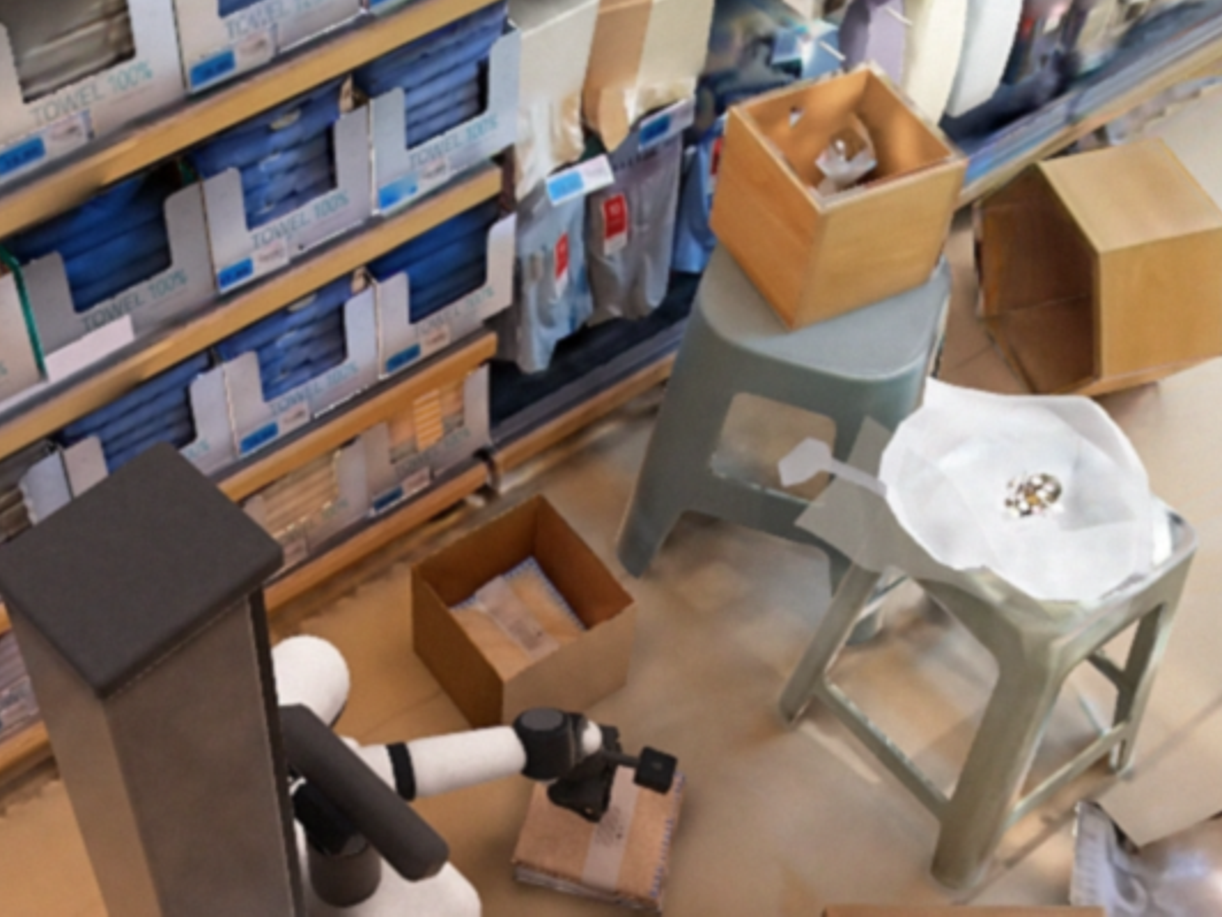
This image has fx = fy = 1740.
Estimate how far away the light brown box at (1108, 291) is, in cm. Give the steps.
True span ≈ 34.1 cm
Edge pixels: (1081, 154), (1127, 388)
Span in the image = √((1127 - 1081)² + (388 - 154)²) = 238 px
Depth = focal length × true span / span in the image = 1740 × 34.1 / 238 = 249.3 cm
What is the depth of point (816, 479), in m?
2.521
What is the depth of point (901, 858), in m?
2.132
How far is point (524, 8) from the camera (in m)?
2.042
